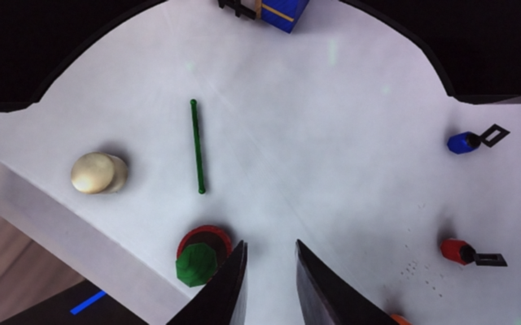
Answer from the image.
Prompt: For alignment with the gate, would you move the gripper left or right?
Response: left

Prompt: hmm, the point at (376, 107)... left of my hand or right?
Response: right

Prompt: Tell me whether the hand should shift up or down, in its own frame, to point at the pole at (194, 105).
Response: up

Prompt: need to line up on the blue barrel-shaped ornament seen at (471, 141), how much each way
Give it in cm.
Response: 15.8 centimetres to the right, then 4.1 centimetres up

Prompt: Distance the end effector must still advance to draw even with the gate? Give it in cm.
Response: 11.7 centimetres

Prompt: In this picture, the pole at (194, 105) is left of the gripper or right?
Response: left

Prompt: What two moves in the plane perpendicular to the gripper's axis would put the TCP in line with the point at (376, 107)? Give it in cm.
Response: 9.6 centimetres to the right, then 6.5 centimetres up

